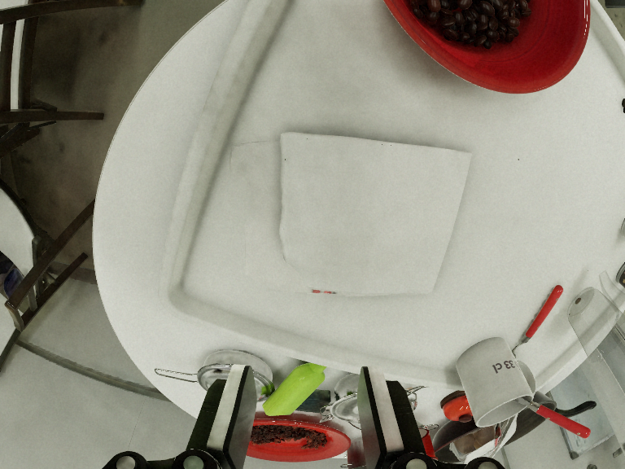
Prompt: How far off is the spot at pixel [274, 190] from whoever took this picture? Tell me briefly.
Response: Maybe 0.220 m.

Prompt: How far back from the white mug at [487, 374] is the chair at [19, 233] along the optical axis? Tell me briefly.
Response: Something like 0.352 m.

Prompt: What's the camera depth reading for the white towel at [339, 238]? Tell me briefly.
Response: Estimated at 0.229 m.

Prompt: Is the spot at pixel [37, 184] located more distant from the camera compared to the dark beans at [470, 39]?
Response: Yes.

Prompt: In this picture, how far from the camera is the clear container at [592, 327]? Tell me briefly.
Response: The camera is 0.242 m from the clear container at [592, 327].

